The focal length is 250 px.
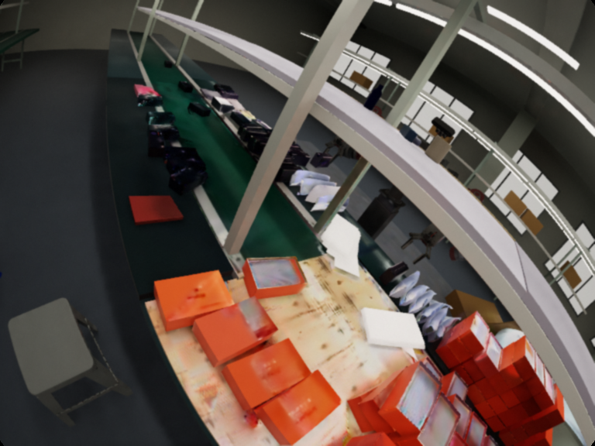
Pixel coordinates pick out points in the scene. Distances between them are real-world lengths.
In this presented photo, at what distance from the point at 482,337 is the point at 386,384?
21.27 inches

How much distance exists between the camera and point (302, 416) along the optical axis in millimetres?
451

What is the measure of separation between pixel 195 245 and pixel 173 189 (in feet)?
0.869

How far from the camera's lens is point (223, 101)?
1599 mm

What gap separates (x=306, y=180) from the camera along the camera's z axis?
1213mm

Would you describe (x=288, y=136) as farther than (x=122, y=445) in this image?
No

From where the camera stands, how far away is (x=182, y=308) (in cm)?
52.6

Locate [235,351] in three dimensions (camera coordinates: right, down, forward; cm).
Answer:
(-14.0, 28.9, 50.8)

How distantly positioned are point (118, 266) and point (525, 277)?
1.764 m

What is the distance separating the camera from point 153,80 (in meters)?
1.603

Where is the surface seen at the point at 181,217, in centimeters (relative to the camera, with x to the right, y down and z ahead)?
(-38.0, -1.9, 77.4)

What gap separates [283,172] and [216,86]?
1346 mm

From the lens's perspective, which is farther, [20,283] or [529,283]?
[20,283]

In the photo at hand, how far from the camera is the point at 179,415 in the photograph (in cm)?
86.7

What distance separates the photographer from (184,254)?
69.6 cm

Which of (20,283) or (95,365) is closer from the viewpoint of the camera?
(95,365)

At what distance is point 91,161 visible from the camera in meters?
1.671
